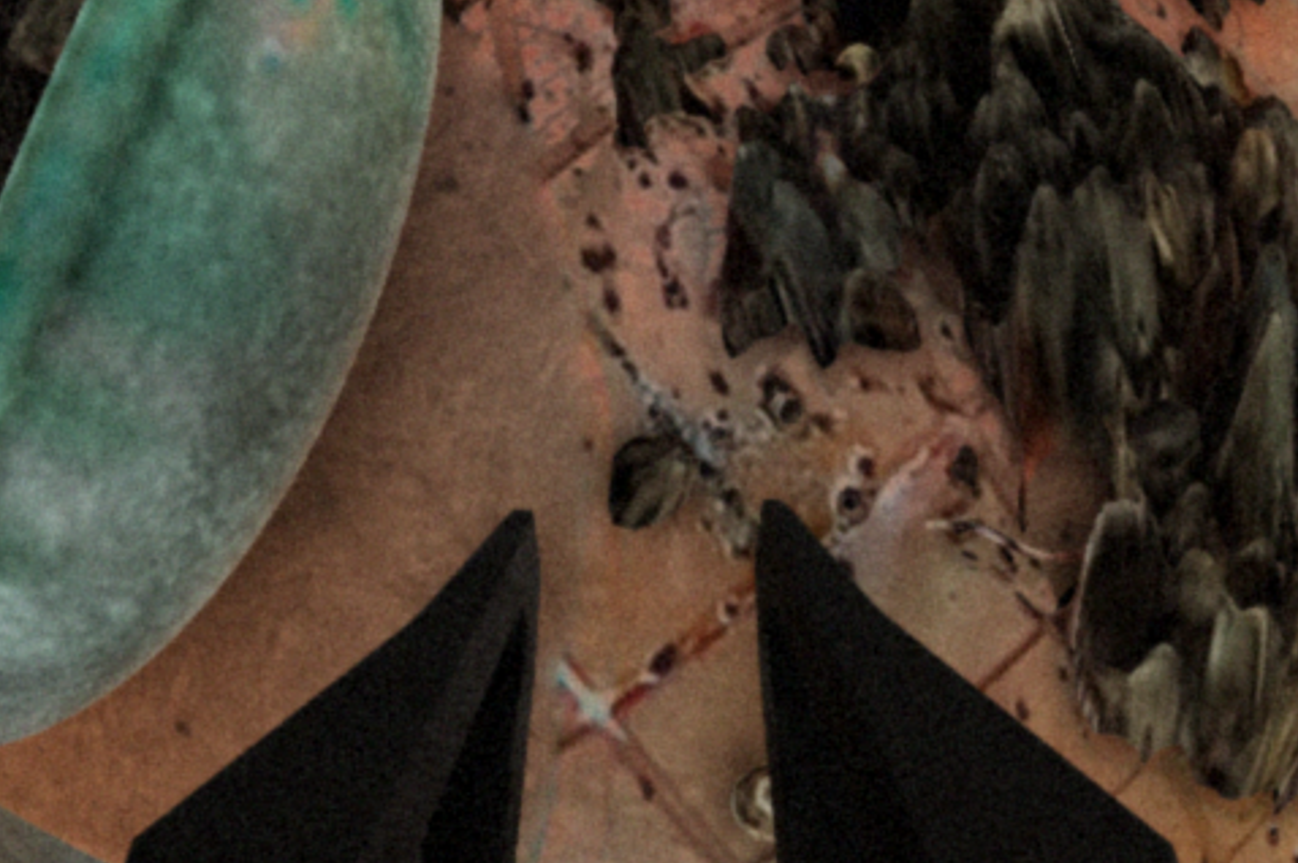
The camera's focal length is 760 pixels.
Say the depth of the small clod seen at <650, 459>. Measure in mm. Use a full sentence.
The estimated depth of the small clod seen at <650, 459> from the camera is 138 mm.
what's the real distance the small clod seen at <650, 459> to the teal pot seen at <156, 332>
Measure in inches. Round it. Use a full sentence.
distance from the small clod seen at <650, 459> to the teal pot seen at <156, 332> is roughly 3 in
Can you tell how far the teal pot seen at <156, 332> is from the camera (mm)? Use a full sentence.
The distance from the camera to the teal pot seen at <156, 332> is 70 mm.
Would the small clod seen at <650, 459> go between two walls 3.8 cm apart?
yep
